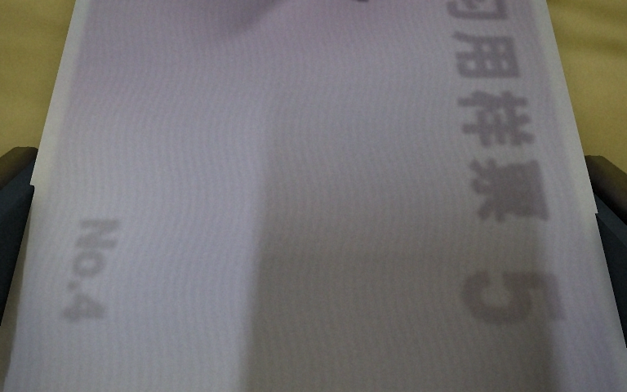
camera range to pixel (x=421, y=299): 6.1 centimetres
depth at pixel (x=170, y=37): 7.7 centimetres
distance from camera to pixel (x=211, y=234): 6.4 centimetres
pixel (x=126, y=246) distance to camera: 6.4 centimetres
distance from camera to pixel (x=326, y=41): 7.7 centimetres
